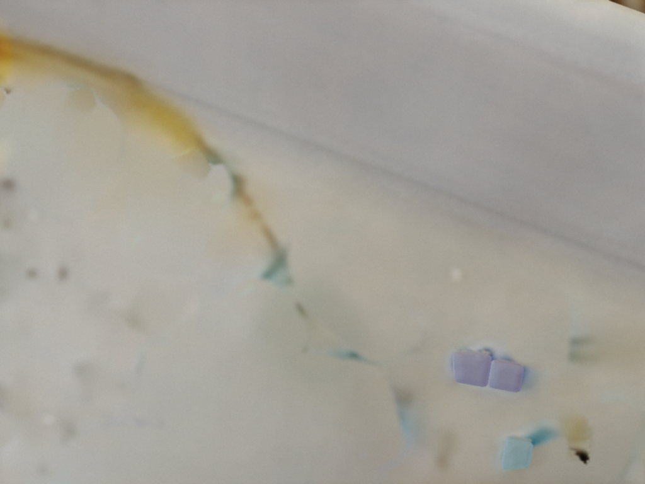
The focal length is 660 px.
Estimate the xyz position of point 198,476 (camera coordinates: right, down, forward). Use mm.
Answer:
(-19, 35, 99)

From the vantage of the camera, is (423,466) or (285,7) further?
(423,466)

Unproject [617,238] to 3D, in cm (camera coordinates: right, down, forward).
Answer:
(4.1, 0.0, 9.1)

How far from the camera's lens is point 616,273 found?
0.308 ft

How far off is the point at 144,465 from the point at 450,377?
0.047m

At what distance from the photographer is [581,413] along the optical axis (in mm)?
96

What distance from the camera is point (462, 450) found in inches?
3.82

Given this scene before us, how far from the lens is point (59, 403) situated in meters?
0.099

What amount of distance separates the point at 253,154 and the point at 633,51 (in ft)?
0.164

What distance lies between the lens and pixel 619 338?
95 mm

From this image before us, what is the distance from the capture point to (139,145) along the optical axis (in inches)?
3.74

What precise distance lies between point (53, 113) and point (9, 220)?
0.056ft

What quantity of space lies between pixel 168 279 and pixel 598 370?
6.4 cm

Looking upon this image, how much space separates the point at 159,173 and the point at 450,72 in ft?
0.143

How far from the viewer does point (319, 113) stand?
3.50 inches

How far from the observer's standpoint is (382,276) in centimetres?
9.5

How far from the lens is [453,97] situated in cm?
8.0

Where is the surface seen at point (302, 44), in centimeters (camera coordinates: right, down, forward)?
(-0.2, -2.4, 8.1)

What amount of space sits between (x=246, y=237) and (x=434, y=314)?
1.16 inches
